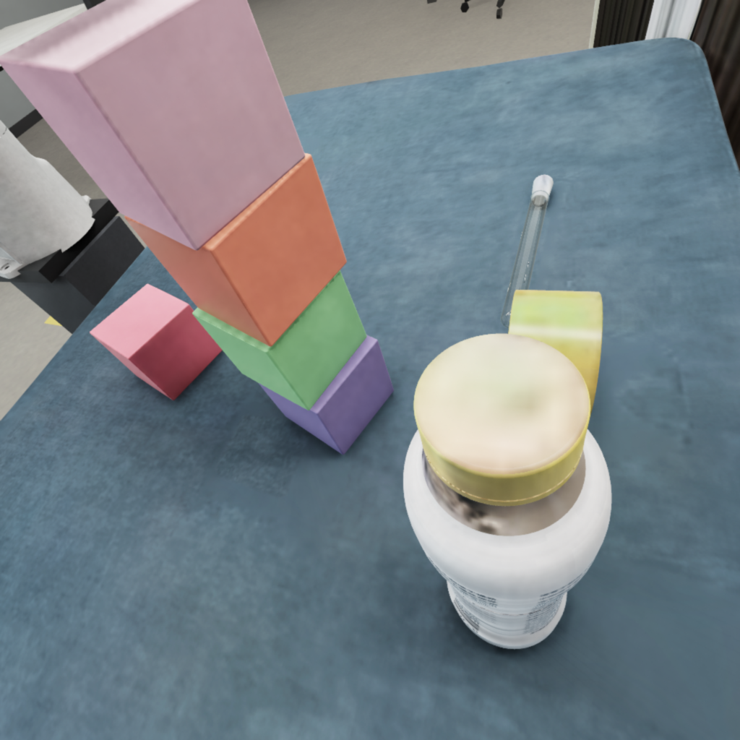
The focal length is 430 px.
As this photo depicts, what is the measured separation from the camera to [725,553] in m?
0.24

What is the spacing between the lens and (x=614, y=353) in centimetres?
33.7

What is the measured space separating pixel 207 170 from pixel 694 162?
0.50 metres

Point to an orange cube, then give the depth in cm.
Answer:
(270,246), 20.6 cm

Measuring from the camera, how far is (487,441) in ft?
0.31

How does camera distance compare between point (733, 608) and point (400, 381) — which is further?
point (400, 381)

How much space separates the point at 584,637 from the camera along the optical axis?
238 millimetres

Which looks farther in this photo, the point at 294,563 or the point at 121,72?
the point at 294,563

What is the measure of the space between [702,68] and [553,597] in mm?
712

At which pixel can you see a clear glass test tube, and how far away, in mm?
(530, 249), 402 mm

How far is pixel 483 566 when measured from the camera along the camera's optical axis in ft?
0.38

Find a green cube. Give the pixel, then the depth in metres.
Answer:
(337, 330), 0.279 metres

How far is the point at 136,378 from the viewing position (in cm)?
45.1

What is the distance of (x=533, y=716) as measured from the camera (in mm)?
224

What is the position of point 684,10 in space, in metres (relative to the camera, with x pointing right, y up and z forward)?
(0.440, 0.503, 0.604)

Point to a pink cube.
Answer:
(187,66)

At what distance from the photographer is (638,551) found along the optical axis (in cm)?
25.6

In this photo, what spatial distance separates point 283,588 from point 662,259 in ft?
1.35

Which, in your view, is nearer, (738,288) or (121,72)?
(121,72)

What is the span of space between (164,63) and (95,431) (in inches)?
14.87

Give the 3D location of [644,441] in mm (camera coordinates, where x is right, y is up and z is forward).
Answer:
(186, -48, 292)

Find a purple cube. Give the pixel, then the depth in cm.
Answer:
(369, 373), 32.0 cm
